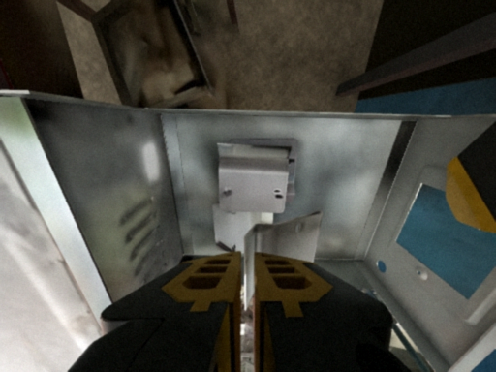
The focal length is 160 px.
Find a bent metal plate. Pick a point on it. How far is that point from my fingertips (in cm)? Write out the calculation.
Where the fingertips would meet: at (247, 263), depth ≈ 9.5 cm
Bent metal plate: at (237, 172), depth ≈ 13.6 cm
Forward = object depth − fingertip depth = 13.6 − 9.5 = 4.1 cm
Right of the fingertips ≈ -0.9 cm
Down from the fingertips ≈ -5.9 cm
Total distance = √(forward² + right² + down²) = √(4.1² + (-0.9)² + (-5.9)²) = 7.2 cm
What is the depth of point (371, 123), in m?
0.13
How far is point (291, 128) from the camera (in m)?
0.13
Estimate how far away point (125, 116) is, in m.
0.09
